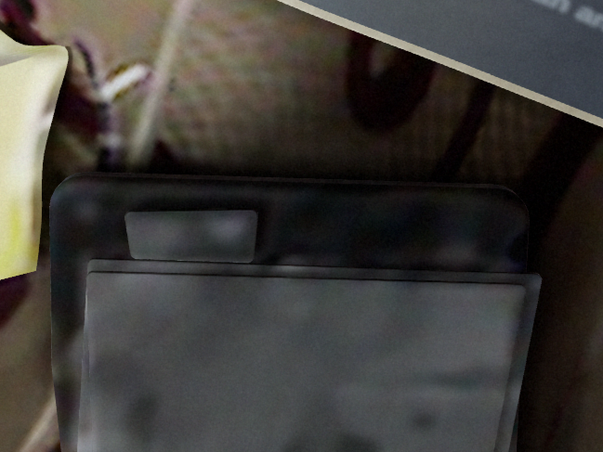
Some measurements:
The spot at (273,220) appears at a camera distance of 13.8 cm.
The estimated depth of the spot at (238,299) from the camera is 14.0 cm.
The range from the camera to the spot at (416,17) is 13.5 cm.
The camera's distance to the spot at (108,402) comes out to 14.4 cm.
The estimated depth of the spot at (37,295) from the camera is 14.8 cm.
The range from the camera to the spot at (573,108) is 14.0 cm.
